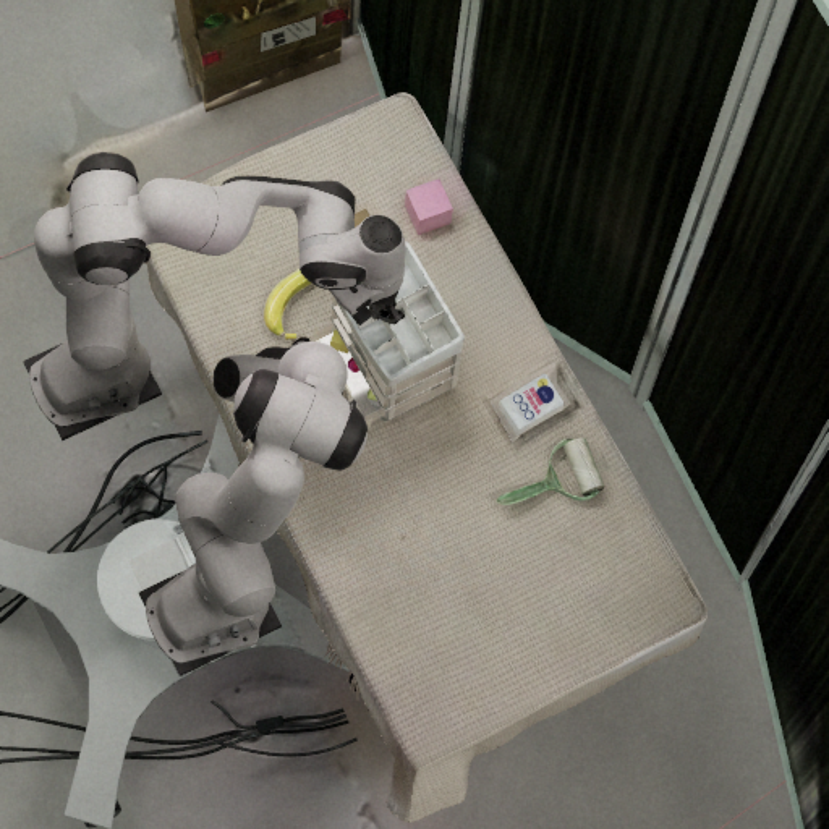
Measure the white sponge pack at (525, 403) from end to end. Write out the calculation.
Physical size ≈ 12.8 cm
Edge pixels: (500, 420), (558, 383)
Size in the image = sqrt((558 - 500)^2 + (420 - 383)^2) = 69 px
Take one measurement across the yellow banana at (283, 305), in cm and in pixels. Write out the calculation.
Physical size ≈ 12.5 cm
Edge pixels: (276, 335), (293, 272)
Size in the image = sqrt((293 - 276)^2 + (335 - 272)^2) = 65 px
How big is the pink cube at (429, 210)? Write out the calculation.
Physical size ≈ 8.7 cm
Edge pixels: (421, 184), (435, 227)
Size in the image = sqrt((435 - 421)^2 + (227 - 184)^2) = 45 px
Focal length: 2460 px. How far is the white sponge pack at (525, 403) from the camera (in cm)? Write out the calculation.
Depth = focal length * physical size / size in the image = 2460 * 12.8 / 69 = 456.3 cm
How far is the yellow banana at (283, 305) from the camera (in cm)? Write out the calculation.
Depth = focal length * physical size / size in the image = 2460 * 12.5 / 65 = 473.1 cm
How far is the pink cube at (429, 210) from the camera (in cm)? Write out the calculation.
Depth = focal length * physical size / size in the image = 2460 * 8.7 / 45 = 475.6 cm
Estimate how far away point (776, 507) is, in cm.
481.2
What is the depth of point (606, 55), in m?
4.267
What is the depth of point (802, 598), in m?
4.709
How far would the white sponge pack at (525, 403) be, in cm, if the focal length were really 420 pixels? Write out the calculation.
Depth = focal length * physical size / size in the image = 420 * 12.8 / 69 = 77.9 cm
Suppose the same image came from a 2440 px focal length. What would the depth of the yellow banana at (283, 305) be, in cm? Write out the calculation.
Depth = focal length * physical size / size in the image = 2440 * 12.5 / 65 = 469.2 cm
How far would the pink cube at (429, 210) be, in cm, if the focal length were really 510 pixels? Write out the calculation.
Depth = focal length * physical size / size in the image = 510 * 8.7 / 45 = 98.6 cm
